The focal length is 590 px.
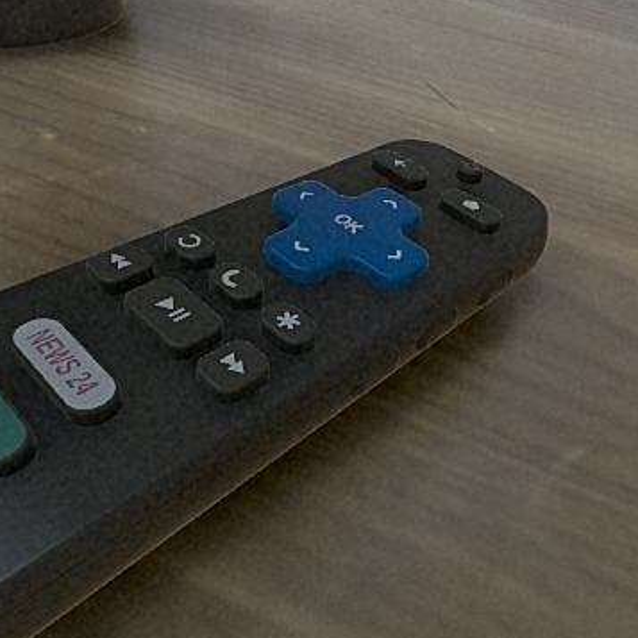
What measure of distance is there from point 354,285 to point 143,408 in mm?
36

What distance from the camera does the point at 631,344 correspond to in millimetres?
114

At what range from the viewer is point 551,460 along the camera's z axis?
0.092 m

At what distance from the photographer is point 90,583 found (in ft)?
0.208

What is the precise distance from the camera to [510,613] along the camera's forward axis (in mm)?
74

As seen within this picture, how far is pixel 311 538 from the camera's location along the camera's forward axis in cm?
8.1

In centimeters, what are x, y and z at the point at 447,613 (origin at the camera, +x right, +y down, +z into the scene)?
(1.7, 3.8, 7.4)

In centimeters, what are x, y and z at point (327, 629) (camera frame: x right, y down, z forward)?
(0.1, 3.9, 7.2)

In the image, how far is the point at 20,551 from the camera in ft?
0.192

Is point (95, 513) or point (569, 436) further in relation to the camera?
point (569, 436)

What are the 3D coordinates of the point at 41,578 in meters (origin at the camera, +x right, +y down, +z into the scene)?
(-0.026, 0.025, 0.059)

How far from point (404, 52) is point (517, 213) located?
139mm

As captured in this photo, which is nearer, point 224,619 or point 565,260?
point 224,619

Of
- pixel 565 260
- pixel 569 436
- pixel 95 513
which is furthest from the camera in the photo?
pixel 565 260

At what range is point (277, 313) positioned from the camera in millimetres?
81

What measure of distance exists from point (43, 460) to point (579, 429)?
0.263 feet

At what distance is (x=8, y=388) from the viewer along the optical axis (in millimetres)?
73

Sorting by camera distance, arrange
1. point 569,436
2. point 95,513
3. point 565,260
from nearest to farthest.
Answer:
1. point 95,513
2. point 569,436
3. point 565,260

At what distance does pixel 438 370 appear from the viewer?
0.345 ft

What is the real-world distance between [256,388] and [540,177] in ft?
0.399

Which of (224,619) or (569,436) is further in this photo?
(569,436)

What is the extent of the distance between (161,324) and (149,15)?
0.611ft
